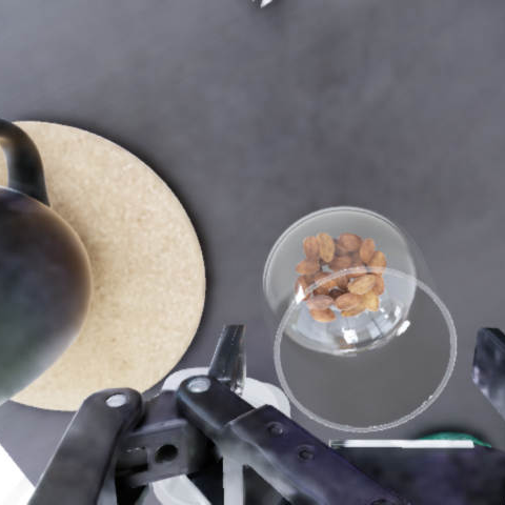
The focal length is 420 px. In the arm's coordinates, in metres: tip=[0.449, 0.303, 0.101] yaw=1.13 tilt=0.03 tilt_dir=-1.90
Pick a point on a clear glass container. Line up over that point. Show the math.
Clear glass container: pixel (379, 382)
Going straight down, the gripper lands at: (334, 270)
Gap right in the image ≈ 0.018 m
Gap up in the image ≈ -0.038 m
Image right, in the arm's axes = (cos(yaw), sin(yaw)) = (cos(1.13), sin(1.13)) = (0.427, 0.904)
Image up, in the arm's axes = (-sin(yaw), cos(yaw)) = (-0.904, 0.427)
Move = gap right * image right + gap up * image up = 0.018 * (0.427, 0.904) + (-0.038) * (-0.904, 0.427) = (0.042, 0.000) m
New position = tip + move = (0.449, 0.303) + (0.042, 0.000) = (0.491, 0.303) m
Distance to move = sqrt(0.042^2 + 0.000^2) = 0.042 m
Lined up to begin with (within 0.02 m)? 0.042 >= 0.02, so no
